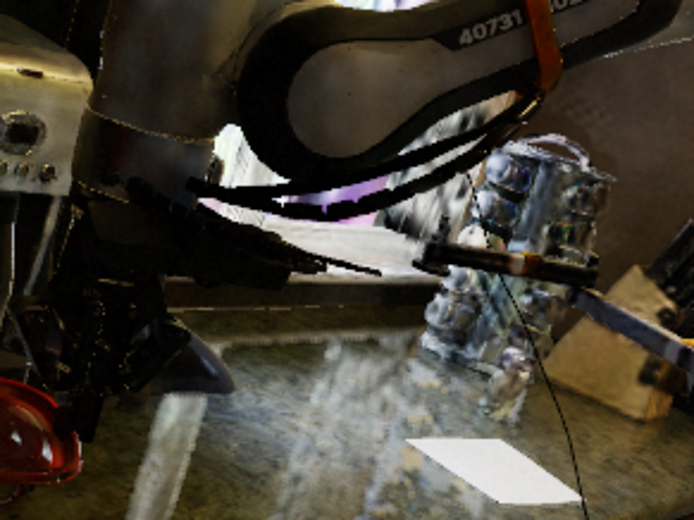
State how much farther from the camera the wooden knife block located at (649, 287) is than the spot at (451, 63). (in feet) 4.2
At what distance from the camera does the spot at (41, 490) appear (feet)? 3.5
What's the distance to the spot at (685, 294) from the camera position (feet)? 6.5
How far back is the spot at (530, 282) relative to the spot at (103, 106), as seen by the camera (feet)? 4.0
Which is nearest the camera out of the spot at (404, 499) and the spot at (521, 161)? spot at (404, 499)
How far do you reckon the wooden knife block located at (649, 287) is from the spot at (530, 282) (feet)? 0.6
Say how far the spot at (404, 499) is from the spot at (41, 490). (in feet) 1.4
